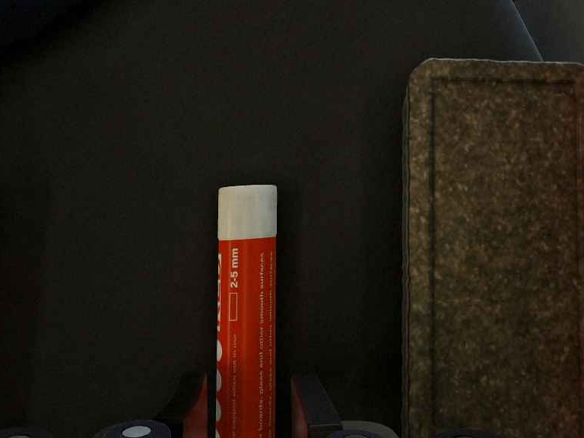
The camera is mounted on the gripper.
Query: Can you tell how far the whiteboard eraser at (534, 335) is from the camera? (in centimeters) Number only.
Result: 11.8
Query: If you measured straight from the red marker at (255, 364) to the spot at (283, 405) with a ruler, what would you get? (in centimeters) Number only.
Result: 2.3
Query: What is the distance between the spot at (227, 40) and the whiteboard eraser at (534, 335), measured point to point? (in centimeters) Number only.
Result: 12.9
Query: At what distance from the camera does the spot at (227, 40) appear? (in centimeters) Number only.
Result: 14.7
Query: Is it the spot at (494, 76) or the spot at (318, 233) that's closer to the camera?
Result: spot at (494, 76)
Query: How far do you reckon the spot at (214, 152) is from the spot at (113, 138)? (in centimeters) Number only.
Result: 3.4
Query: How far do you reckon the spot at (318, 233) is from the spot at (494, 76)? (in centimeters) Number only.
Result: 6.7
